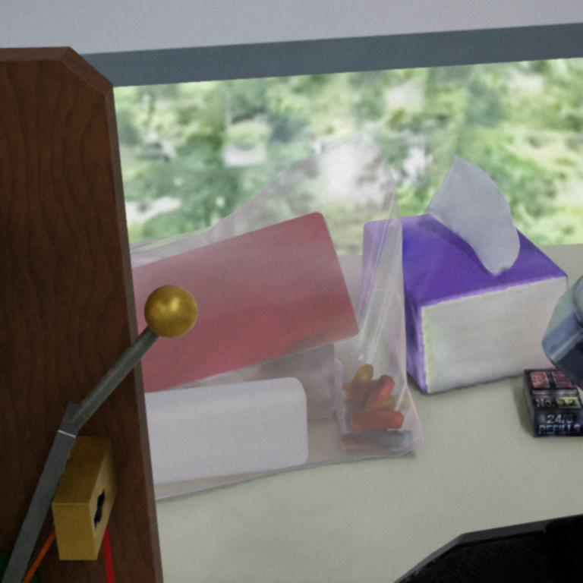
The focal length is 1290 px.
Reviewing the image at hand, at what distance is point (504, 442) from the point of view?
729 mm

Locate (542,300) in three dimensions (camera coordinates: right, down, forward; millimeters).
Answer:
(150, 5, 775)

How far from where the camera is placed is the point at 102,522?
1.387 ft

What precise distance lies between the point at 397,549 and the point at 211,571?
0.093 m

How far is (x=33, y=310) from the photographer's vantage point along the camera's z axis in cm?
41.9

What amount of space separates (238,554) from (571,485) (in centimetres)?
18.3

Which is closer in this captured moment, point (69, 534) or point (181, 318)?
point (181, 318)

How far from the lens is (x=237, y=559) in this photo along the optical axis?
2.109 ft

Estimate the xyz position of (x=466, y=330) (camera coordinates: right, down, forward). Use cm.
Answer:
(10.3, 2.3, 76.4)

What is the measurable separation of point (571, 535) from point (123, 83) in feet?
2.991

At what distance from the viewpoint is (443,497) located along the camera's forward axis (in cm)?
68.3

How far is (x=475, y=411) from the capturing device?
2.493 feet

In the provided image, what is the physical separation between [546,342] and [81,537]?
0.185 metres

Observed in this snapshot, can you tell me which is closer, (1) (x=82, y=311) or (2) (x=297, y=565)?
(1) (x=82, y=311)

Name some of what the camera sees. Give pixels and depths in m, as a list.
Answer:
- armature (172,311): 0.379 m

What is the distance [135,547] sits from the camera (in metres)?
0.459

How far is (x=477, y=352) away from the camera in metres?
0.773

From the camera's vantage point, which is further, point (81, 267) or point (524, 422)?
point (524, 422)
